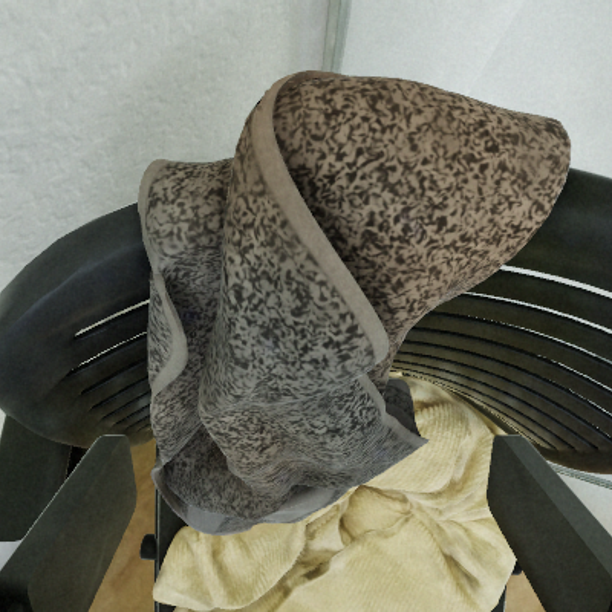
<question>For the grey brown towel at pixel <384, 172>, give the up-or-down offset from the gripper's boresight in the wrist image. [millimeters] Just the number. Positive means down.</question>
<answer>-69</answer>
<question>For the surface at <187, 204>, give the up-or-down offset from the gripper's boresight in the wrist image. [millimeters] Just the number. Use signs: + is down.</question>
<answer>-57</answer>
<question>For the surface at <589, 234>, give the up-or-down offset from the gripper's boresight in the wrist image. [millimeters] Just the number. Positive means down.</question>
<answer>-43</answer>
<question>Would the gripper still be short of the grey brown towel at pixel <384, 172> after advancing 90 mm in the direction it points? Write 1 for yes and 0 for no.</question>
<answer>0</answer>
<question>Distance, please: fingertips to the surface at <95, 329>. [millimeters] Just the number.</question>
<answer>141</answer>
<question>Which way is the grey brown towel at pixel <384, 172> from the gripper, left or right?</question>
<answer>right</answer>
